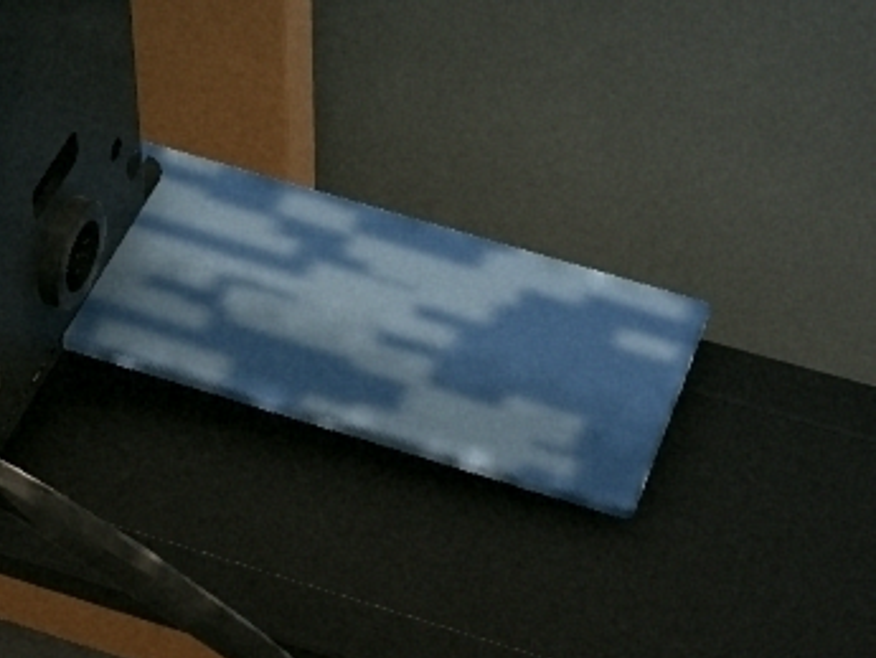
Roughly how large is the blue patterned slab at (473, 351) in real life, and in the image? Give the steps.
Actual size: about 9.5 cm
Edge pixels: (119, 245), (672, 412)
Apparent size = sqrt((672 - 119)^2 + (412 - 245)^2) = 578 px
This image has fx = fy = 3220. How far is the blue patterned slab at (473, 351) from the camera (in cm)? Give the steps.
Distance = focal length * actual size / apparent size = 3220 * 9.5 / 578 = 52.9 cm
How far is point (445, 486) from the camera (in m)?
0.511
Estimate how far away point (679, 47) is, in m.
1.058
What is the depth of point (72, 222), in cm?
50.1
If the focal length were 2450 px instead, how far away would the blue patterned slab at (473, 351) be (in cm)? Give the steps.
Distance = focal length * actual size / apparent size = 2450 * 9.5 / 578 = 40.3 cm
